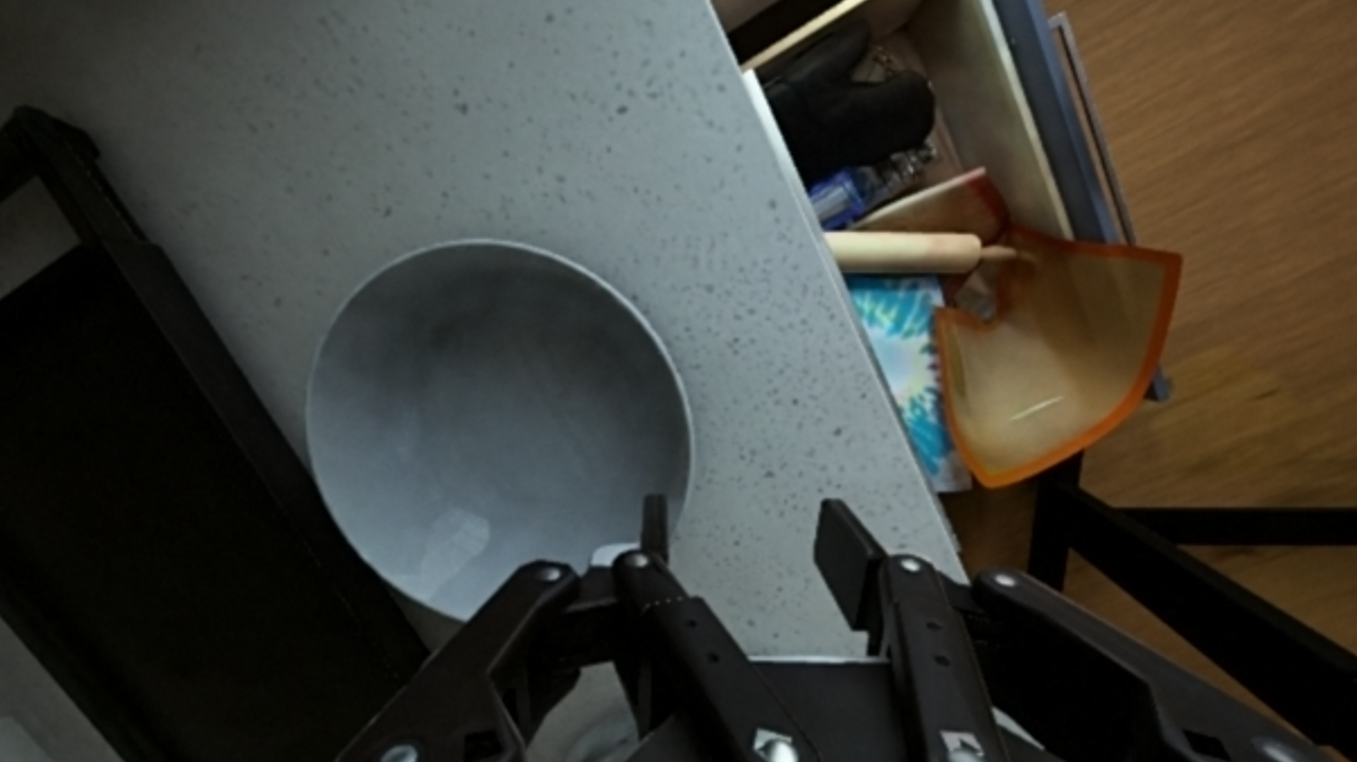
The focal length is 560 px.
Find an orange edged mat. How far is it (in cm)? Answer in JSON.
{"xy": [1053, 339], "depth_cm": 88.1}
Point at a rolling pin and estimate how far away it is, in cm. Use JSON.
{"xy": [963, 260], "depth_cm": 84.6}
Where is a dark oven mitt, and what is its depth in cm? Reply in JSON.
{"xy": [889, 116], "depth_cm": 78.1}
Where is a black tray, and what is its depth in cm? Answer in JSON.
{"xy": [156, 528], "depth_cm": 33.4}
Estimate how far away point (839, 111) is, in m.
0.78
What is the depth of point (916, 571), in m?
0.12
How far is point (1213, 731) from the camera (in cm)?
8.3
